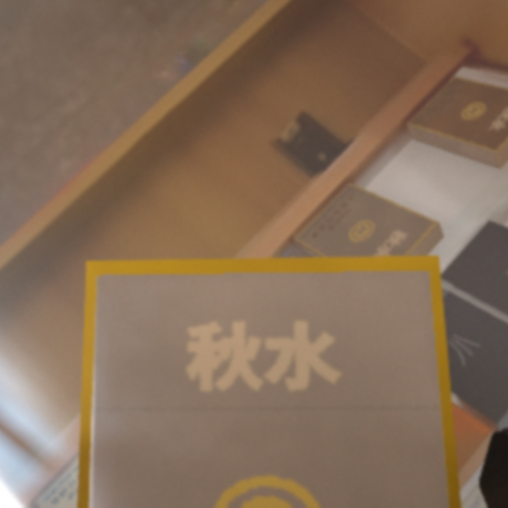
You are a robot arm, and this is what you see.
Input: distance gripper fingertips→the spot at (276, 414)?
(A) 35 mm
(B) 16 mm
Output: (B)
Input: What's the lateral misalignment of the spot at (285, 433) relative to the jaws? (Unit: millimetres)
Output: 9 mm right
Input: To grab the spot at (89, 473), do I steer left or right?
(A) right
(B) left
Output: (B)
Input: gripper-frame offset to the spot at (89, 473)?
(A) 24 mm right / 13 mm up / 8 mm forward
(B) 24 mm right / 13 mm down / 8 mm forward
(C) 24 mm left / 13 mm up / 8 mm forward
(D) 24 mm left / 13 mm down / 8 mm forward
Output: (D)
